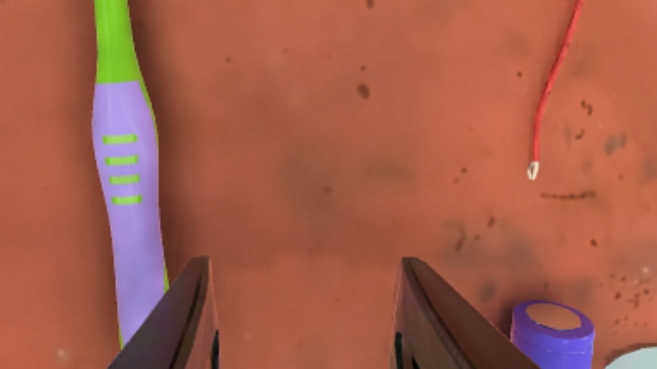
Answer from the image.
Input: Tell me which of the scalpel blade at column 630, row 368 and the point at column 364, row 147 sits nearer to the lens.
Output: point at column 364, row 147
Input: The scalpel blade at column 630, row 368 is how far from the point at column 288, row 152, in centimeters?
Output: 11.2
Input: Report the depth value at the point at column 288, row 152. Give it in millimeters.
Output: 133
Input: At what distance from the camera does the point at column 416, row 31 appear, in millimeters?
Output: 131
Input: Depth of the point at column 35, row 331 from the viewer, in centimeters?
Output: 13.2
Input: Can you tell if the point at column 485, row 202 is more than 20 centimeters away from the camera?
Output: Nope.
